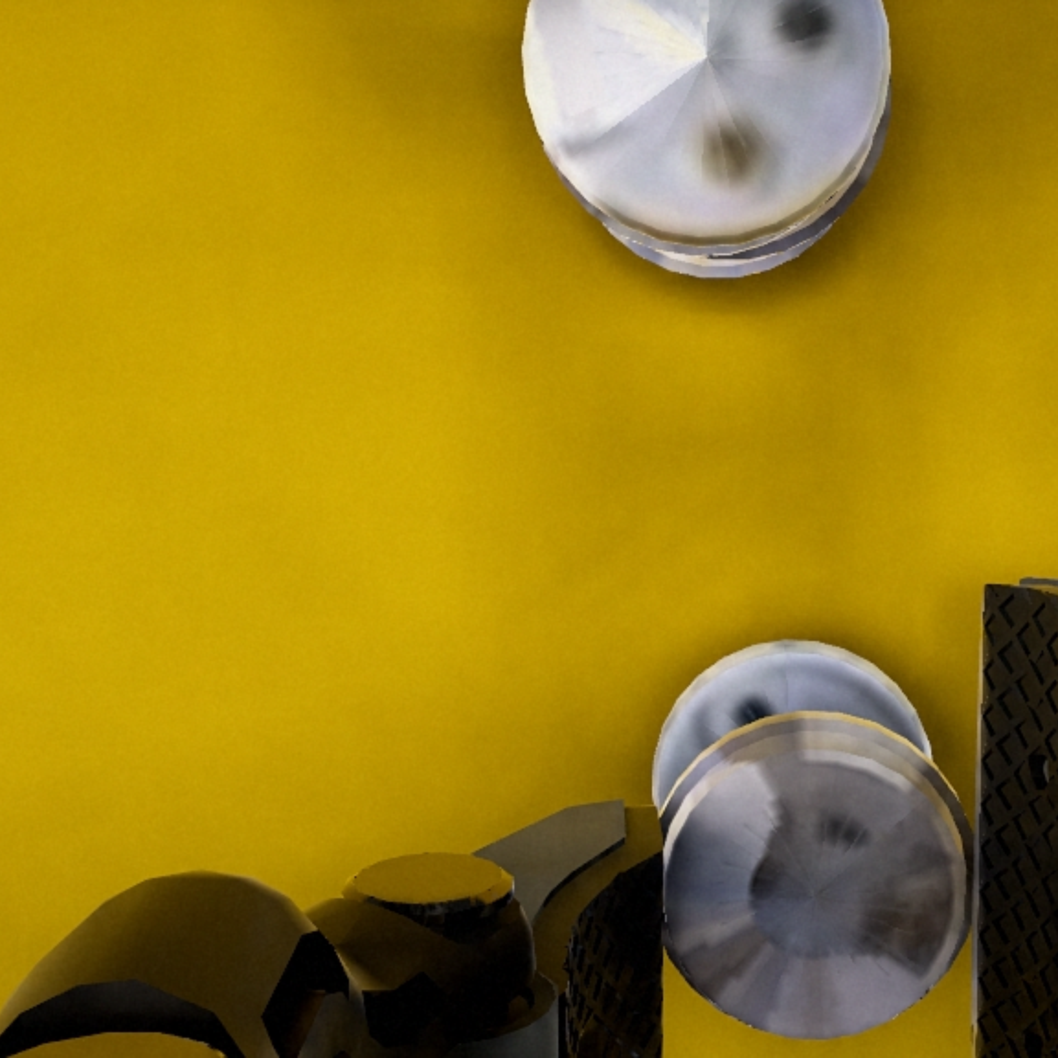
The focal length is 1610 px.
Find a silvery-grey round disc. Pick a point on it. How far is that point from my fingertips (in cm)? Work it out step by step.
Where the fingertips would meet: at (811, 890), depth: about 12.9 cm
Silvery-grey round disc: at (776, 816), depth: about 12.2 cm
Forward = object depth - fingertip depth = 12.2 - 12.9 = -0.7 cm
Right of the fingertips: about -0.3 cm
Down from the fingertips: about -0.7 cm
Distance = sqrt(forward^2 + right^2 + down^2) = sqrt((-0.7)^2 + (-0.3)^2 + (-0.7)^2) = 1.0 cm
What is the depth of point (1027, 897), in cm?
10.3
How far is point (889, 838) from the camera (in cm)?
12.2
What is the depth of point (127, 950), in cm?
5.0
